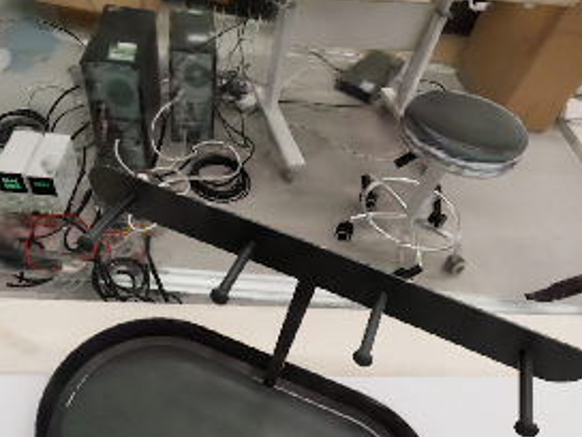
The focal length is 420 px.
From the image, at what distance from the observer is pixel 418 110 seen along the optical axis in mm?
1133

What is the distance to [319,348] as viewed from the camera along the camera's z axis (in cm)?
39.8

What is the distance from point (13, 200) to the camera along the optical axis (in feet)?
3.836

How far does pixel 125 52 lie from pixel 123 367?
1170mm

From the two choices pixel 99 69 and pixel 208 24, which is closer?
pixel 99 69

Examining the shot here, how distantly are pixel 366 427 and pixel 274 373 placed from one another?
9.3cm

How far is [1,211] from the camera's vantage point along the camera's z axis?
3.987 feet

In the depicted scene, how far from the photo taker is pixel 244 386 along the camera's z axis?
329mm

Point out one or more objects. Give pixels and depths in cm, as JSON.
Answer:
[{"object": "stool", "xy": [452, 142], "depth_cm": 105.1}, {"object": "power supply", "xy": [58, 153], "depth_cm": 121.1}, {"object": "computer tower", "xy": [116, 61], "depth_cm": 125.2}]

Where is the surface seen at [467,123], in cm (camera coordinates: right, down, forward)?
(41.5, -21.0, 111.8)

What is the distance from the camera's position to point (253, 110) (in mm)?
1870

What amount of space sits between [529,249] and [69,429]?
5.297 ft

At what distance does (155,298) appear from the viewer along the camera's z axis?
110.0 centimetres

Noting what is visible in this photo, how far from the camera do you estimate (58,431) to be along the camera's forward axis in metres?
0.274

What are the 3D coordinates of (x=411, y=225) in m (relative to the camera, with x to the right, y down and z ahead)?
(0.374, 0.043, 1.402)

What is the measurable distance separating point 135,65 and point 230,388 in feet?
3.795

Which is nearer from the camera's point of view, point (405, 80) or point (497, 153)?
point (497, 153)

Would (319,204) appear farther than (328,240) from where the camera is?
Yes
